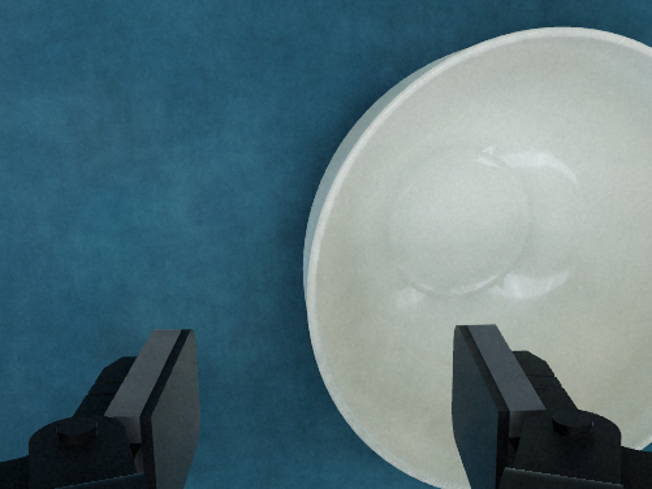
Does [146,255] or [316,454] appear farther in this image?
[316,454]

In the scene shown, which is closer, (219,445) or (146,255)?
(146,255)

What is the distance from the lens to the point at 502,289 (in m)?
0.270

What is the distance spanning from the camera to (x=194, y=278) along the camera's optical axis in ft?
0.829

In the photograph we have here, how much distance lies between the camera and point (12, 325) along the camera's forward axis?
24.4 cm

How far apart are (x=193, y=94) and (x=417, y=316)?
93 mm

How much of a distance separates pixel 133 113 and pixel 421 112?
0.079 meters

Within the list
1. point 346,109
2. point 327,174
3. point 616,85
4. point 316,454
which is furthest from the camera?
point 316,454

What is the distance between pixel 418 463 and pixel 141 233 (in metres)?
0.099

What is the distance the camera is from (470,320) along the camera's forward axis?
0.268 meters

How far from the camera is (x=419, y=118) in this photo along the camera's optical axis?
0.795 ft

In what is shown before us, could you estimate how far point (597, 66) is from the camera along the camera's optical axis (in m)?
0.222

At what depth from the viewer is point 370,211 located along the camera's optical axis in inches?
9.87

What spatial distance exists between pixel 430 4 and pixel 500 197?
0.199ft

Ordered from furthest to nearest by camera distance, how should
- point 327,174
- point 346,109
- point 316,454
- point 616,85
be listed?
point 316,454
point 346,109
point 616,85
point 327,174

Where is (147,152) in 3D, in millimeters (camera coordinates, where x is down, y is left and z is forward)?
(-25, 49, 240)

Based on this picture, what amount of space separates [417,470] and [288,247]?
77mm

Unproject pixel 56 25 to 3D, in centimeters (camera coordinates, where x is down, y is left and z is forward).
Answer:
(-5.7, 7.0, 22.7)

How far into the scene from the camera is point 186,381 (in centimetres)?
14.6

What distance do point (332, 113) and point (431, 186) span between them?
0.120 feet

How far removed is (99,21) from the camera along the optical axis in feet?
0.751

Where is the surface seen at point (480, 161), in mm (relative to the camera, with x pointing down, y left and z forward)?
(-25, -46, 259)

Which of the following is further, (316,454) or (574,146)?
(316,454)
